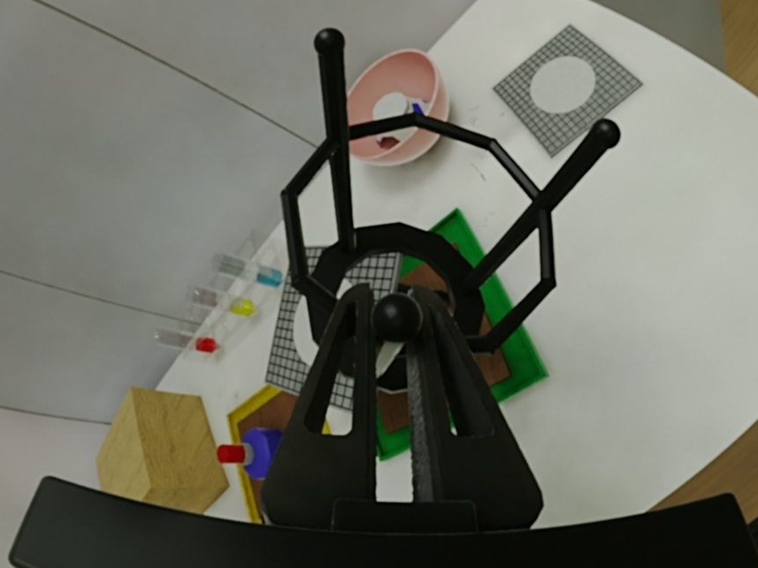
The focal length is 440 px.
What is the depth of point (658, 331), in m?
0.300
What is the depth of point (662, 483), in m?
0.262
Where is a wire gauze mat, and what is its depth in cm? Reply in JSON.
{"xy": [579, 75], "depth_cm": 39.5}
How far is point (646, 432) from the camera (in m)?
0.284
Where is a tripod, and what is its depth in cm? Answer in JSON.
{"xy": [403, 241], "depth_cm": 24.1}
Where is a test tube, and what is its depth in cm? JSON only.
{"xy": [201, 296], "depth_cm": 57.0}
